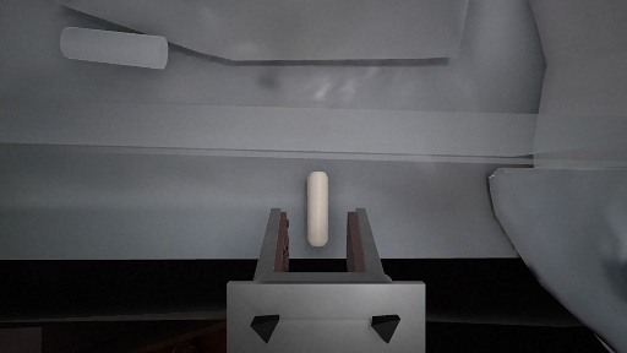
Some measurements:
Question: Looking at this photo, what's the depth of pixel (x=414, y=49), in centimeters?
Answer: 23.5 cm or so.

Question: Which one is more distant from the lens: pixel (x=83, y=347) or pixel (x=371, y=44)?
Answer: Pixel (x=83, y=347) is deeper.

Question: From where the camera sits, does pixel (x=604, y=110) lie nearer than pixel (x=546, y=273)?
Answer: yes

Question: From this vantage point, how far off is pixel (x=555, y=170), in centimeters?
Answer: The camera is 23.4 cm from pixel (x=555, y=170).

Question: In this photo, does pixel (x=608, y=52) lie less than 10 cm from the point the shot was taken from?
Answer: no

